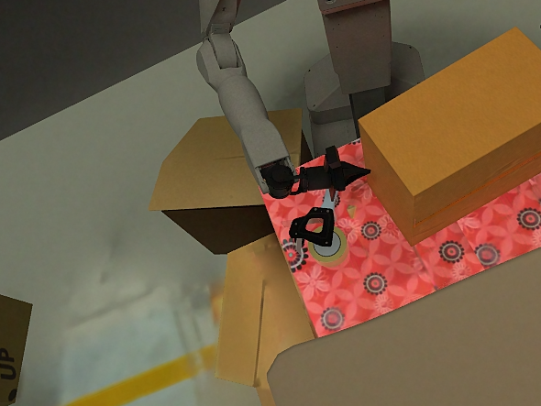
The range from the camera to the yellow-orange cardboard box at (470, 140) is 108 cm.
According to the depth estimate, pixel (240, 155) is 180 cm from the camera.
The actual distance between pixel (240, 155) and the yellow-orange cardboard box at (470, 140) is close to 90 cm.
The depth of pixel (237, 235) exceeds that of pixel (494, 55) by 94 cm.
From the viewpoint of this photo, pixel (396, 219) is 136 cm away.
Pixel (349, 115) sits 215 cm from the camera.
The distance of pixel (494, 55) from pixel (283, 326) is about 103 cm.
